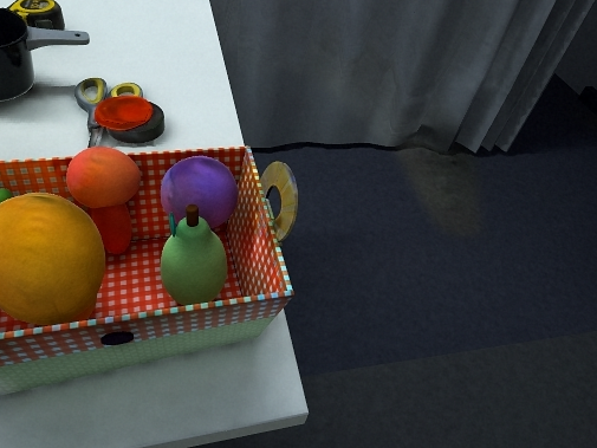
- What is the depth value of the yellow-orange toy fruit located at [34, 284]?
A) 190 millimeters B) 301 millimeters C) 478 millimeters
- B
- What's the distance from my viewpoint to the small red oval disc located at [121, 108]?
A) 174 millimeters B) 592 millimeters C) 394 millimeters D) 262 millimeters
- B
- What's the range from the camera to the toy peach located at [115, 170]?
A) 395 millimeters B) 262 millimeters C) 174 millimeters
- A
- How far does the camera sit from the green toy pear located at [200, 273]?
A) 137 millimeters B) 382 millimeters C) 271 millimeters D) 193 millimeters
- B
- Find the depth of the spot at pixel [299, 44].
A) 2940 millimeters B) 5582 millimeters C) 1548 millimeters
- C
